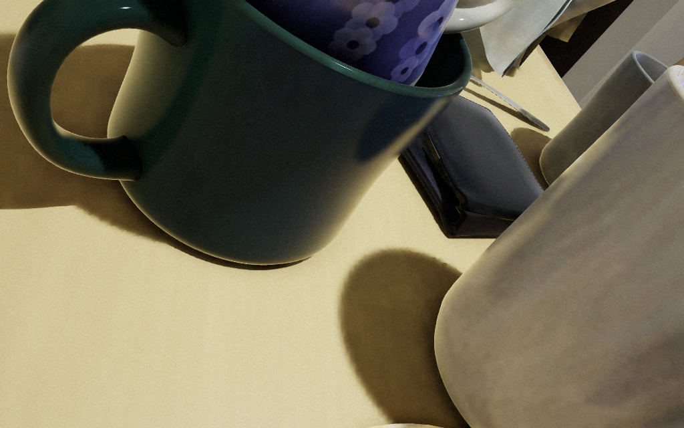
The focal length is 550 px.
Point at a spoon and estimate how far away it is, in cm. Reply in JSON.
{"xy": [546, 128], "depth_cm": 43.3}
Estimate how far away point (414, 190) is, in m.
0.285
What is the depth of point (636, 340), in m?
0.148
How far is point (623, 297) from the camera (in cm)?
14.8
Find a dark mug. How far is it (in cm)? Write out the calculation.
Pixel: (184, 114)
Endpoints: (8, 96), (399, 155)
Apparent span = √((399 - 8)² + (155 - 96)²) = 395 px
Actual span ≈ 10.6 cm
Distance from the camera = focal length × actual span / apparent span = 550 × 10.6 / 395 = 14.8 cm
